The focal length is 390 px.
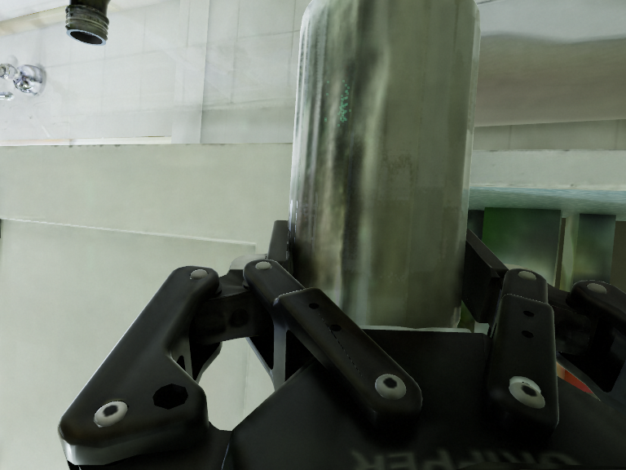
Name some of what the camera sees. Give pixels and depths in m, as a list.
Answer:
- dark glass bottle (88, 28): 0.350 m

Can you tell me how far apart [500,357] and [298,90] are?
11.3 centimetres

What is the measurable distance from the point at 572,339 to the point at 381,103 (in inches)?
3.66

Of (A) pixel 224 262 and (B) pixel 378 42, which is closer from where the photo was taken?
(B) pixel 378 42

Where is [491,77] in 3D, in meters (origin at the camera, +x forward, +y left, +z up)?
(0.317, -0.145, 0.128)

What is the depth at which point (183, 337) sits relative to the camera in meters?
0.093

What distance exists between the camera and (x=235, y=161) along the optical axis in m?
0.284

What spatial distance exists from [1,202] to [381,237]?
0.426m

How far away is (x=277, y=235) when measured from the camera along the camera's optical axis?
14.3 cm

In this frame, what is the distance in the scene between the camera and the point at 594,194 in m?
0.239

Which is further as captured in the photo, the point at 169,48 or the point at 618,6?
the point at 169,48

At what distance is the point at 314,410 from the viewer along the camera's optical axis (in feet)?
0.242

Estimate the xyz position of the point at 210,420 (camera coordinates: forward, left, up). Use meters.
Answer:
(0.300, 0.078, -0.142)

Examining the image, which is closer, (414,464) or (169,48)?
(414,464)

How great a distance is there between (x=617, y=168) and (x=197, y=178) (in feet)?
0.873

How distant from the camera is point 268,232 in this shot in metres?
0.274

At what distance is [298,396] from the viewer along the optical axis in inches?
3.01

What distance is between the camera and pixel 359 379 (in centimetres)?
7.3
